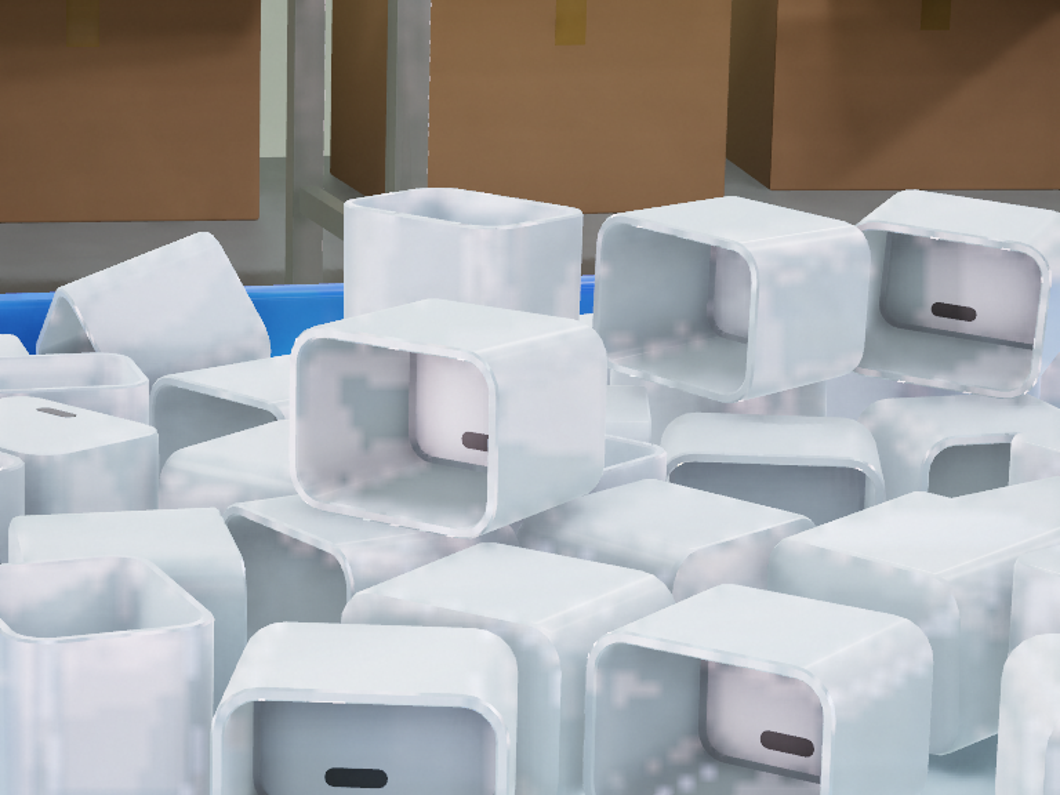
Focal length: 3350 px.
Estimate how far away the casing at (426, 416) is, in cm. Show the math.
True size ≈ 4.9 cm
Edge pixels: (289, 413), (605, 422)
Apparent size = √((605 - 289)² + (422 - 413)²) = 316 px
Depth = focal length × true size / apparent size = 3350 × 4.9 / 316 = 51.9 cm
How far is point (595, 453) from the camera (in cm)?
52.0
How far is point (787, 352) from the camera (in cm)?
58.7
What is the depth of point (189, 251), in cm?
63.5
